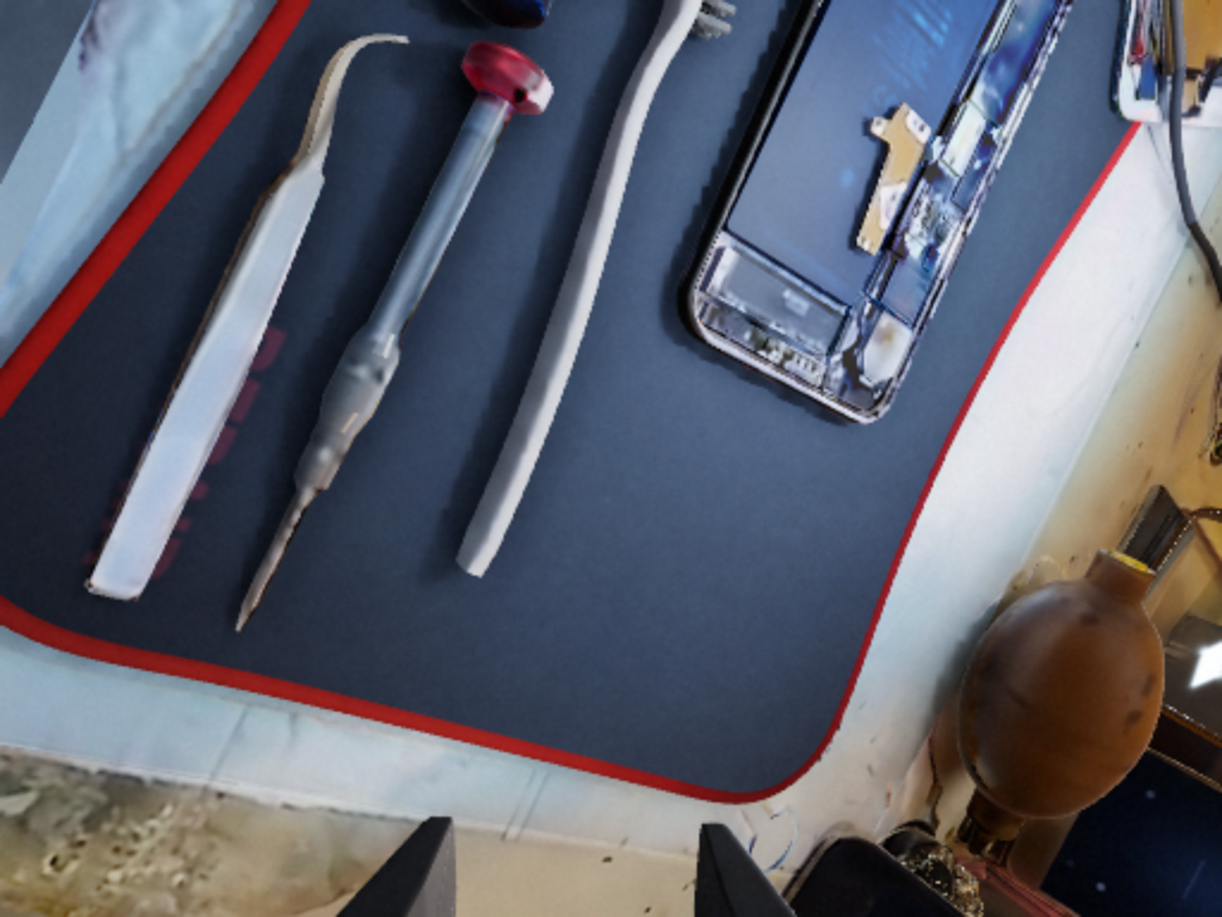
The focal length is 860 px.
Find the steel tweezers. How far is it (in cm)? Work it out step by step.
Position in the image: (223, 368)
Edge pixels: (212, 297), (267, 323)
Size in the image = √((267 - 212)² + (323 - 297)²) = 61 px
Actual size ≈ 1.0 cm
Depth = focal length · actual size / size in the image = 860 · 1.0 / 61 = 14.1 cm
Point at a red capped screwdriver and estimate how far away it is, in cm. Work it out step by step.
Position in the image: (373, 357)
Edge pixels: (238, 614), (520, 51)
Size in the image = √((520 - 238)² + (614 - 51)²) = 630 px
Actual size ≈ 11.8 cm
Depth = focal length · actual size / size in the image = 860 · 11.8 / 630 = 16.1 cm
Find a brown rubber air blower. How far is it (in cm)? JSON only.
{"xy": [1051, 650], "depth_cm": 26.5}
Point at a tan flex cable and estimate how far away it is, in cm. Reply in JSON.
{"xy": [903, 154], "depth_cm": 21.3}
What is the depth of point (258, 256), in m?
0.15
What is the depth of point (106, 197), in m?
0.14
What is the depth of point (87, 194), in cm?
14.4
